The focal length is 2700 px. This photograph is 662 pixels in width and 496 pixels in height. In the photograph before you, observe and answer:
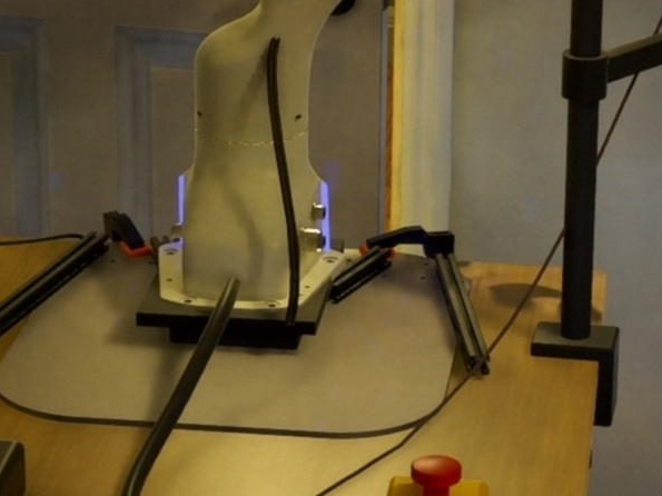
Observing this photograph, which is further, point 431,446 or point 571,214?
point 571,214

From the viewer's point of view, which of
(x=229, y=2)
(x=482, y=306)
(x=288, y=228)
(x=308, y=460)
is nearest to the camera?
(x=308, y=460)

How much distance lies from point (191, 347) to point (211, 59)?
0.275m

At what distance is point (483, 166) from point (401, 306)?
34.89 inches

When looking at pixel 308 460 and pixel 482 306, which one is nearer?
pixel 308 460

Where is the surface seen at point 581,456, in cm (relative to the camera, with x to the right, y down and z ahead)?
(21.8, 18.2, 234.7)

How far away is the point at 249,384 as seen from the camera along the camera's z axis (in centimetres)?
247.5

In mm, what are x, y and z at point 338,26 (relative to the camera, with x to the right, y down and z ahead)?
(10, -278, 3376)

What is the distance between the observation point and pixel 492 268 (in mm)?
2780

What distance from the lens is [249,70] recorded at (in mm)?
2558

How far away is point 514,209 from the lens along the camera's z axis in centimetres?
353.7

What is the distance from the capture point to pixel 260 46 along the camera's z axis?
2550 millimetres

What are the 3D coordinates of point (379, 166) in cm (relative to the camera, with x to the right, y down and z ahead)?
(6.2, -10.4, 342.6)

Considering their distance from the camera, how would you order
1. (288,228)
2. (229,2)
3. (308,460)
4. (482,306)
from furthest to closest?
(229,2)
(482,306)
(288,228)
(308,460)

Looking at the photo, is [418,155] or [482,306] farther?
[418,155]

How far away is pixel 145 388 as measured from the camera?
8.081 feet

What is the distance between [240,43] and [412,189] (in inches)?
39.46

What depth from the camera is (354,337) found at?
2584 millimetres

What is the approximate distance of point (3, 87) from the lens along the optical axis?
139.26 inches

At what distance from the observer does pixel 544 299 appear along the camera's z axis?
2.699 m

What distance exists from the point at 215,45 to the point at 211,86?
0.040m

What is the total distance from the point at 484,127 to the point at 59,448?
1.275 meters

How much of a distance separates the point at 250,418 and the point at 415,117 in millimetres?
1161
